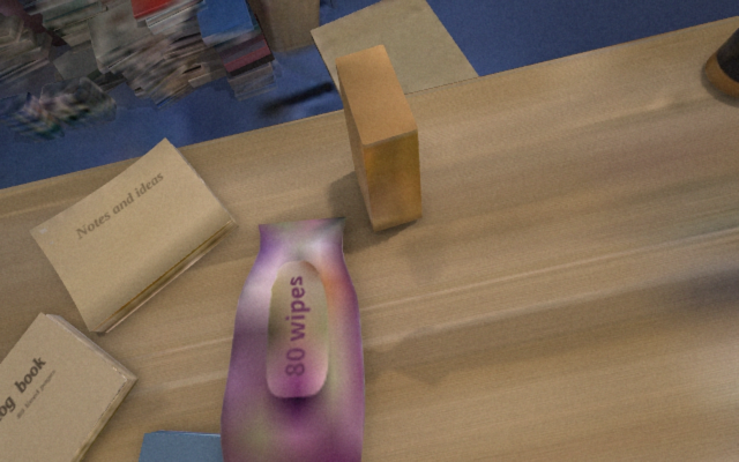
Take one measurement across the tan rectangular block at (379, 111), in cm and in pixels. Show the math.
Actual size ~ 17.0 cm
Endpoints: (368, 48), (399, 223)
Size in the image = sqrt((399 - 368)**2 + (223 - 48)**2) = 178 px
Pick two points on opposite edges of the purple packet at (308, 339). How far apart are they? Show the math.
Actual size ~ 11.3 cm
Endpoints: (232, 339), (362, 339)
Size in the image = 362 - 232 = 130 px
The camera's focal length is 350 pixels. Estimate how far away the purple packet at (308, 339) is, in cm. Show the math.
Depth = focal length * actual size / size in the image = 350 * 11.3 / 130 = 30.4 cm
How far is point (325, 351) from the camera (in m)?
0.287
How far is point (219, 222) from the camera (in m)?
0.383
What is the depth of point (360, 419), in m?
0.273
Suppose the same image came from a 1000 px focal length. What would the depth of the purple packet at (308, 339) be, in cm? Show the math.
Depth = focal length * actual size / size in the image = 1000 * 11.3 / 130 = 86.9 cm
